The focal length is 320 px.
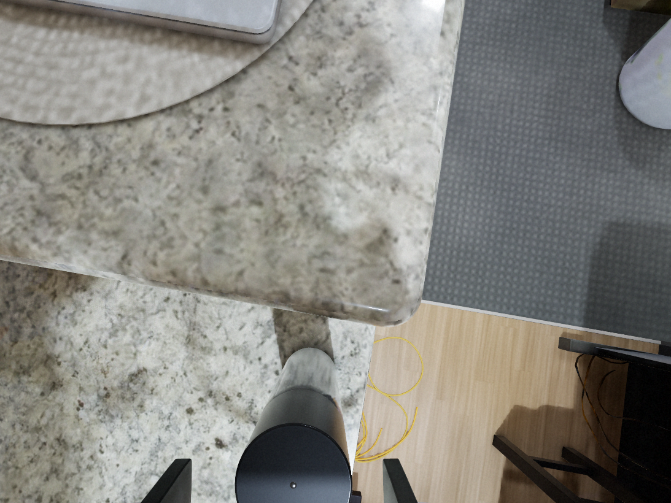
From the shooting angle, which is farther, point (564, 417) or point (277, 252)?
point (564, 417)

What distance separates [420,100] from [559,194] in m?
1.288

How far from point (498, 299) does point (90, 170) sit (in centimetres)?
125.8

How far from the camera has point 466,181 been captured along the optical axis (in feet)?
4.038

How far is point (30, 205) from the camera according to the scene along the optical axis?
0.198 meters

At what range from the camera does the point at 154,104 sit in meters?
0.206

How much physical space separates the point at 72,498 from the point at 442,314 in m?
1.090

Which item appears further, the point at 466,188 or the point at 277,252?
the point at 466,188

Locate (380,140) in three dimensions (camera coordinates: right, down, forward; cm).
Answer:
(2.9, -7.2, 21.2)

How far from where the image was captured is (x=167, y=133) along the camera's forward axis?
0.207 metres

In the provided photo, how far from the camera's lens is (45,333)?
0.992ft

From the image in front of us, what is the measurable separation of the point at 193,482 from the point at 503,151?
4.461 feet

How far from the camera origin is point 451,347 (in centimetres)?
116.3

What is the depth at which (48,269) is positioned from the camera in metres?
0.309

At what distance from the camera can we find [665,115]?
46.39 inches

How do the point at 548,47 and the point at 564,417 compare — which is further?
the point at 548,47

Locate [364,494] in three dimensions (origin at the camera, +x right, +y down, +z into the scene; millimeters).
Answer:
(97, 839, 1097)

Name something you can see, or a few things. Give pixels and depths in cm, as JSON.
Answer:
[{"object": "bottle", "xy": [294, 375], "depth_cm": 21.6}, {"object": "round placemat", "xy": [135, 73], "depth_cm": 20.8}]
